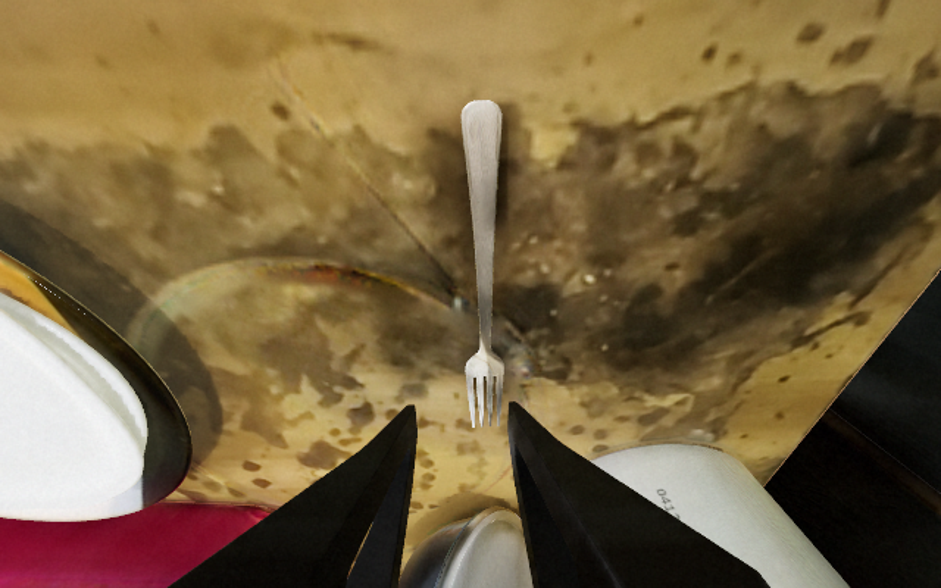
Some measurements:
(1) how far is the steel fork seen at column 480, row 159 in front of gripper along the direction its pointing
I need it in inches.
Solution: 2.0 inches ahead.
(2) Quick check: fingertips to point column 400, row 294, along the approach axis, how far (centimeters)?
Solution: Something like 6.8 centimeters.
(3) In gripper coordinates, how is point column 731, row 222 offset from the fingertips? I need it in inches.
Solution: Using the gripper's own axes, the move from the fingertips to point column 731, row 222 is 5.4 inches to the right, 2.5 inches up and 2.3 inches forward.
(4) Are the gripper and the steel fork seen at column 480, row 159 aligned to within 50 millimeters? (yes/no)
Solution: No.
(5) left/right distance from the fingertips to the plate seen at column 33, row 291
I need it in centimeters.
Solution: About 18.9 centimeters to the left, I think.
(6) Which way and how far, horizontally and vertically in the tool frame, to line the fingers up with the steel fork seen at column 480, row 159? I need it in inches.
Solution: It's 0.3 inches to the right and 3.6 inches up.
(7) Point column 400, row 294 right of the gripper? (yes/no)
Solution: No.
